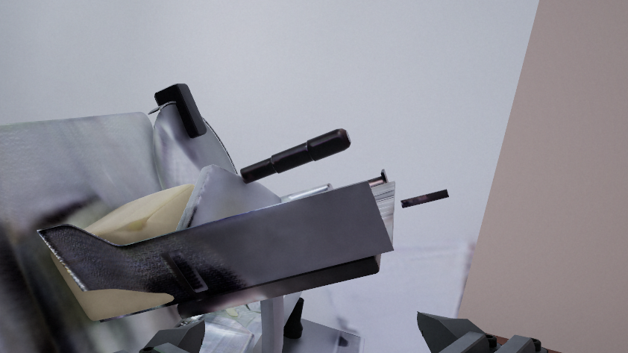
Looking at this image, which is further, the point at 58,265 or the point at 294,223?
the point at 58,265

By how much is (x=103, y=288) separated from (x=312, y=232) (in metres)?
0.19

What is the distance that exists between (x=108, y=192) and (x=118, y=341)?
157 millimetres

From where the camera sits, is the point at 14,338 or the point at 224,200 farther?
the point at 224,200

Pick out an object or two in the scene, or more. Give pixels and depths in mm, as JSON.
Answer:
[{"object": "steel slicer machine carriage", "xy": [351, 232], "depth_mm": 319}]

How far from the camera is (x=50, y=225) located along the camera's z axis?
378 mm

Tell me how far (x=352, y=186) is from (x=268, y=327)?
236 millimetres

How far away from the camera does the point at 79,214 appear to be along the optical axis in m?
0.42

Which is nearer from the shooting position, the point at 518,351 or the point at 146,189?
the point at 518,351

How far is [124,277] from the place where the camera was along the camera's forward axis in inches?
14.14

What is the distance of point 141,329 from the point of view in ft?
1.45

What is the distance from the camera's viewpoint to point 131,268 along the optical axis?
0.35 meters

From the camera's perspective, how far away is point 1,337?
0.989 ft

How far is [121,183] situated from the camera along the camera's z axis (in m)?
0.49

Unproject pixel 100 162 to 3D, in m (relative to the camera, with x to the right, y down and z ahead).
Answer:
(-0.234, -0.015, 0.473)

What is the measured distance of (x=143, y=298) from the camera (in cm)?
36.6

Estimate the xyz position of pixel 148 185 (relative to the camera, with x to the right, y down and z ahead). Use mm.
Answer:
(-209, 12, 547)

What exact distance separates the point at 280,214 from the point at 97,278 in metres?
0.18
